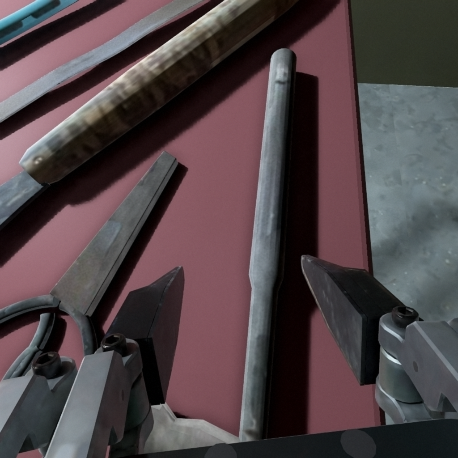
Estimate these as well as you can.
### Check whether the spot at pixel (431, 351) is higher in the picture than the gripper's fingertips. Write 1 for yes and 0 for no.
0.

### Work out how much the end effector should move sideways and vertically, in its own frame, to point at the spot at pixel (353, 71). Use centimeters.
11.9 cm to the right; 11.4 cm up.

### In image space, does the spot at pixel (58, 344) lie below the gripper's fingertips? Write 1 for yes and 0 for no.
1.

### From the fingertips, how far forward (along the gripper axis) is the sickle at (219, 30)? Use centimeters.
19.3 cm.

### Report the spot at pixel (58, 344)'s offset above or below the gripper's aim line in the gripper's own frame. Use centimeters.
8.6 cm down.

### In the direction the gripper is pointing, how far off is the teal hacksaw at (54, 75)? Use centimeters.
20.3 cm.

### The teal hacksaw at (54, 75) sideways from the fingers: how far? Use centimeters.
16.4 cm to the left.

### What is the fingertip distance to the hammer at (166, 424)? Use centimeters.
11.0 cm.

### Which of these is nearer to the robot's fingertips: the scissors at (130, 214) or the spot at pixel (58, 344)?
The scissors at (130, 214).

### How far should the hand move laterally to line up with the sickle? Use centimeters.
0.8 cm to the left.

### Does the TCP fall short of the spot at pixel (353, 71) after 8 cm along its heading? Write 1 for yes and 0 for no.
1

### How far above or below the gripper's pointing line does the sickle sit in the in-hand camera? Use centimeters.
14.5 cm up.

